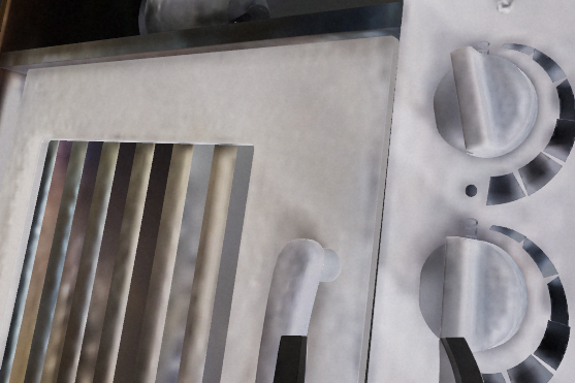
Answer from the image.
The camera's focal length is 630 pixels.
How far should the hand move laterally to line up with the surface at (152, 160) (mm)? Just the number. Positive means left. 115
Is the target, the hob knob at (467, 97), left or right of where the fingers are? right
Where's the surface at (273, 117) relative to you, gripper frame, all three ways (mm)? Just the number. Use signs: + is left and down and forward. (39, -48, 153)
